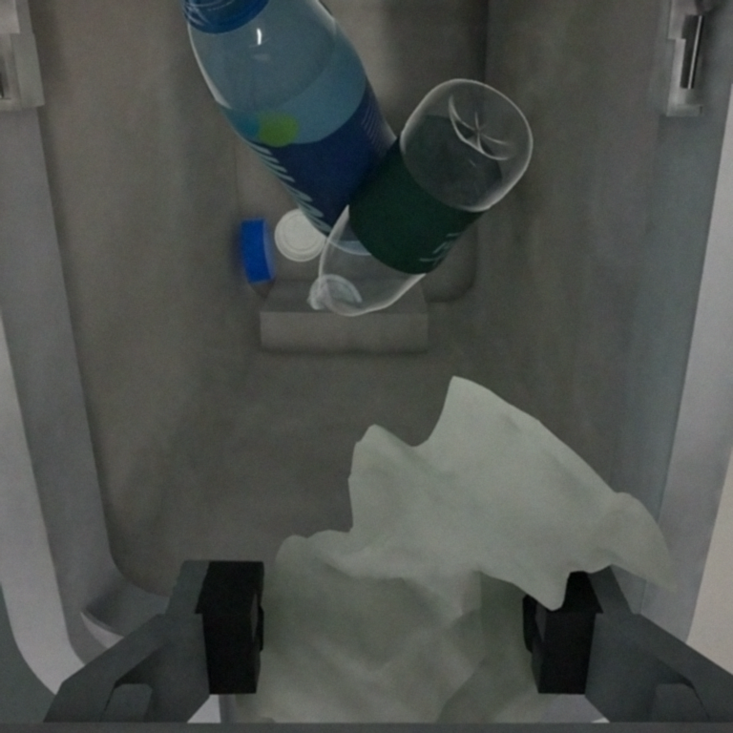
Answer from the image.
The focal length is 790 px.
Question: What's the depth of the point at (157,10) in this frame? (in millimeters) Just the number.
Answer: 325

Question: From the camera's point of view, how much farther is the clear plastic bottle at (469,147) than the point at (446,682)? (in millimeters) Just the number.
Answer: 176

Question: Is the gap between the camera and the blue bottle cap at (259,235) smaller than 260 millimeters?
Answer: No

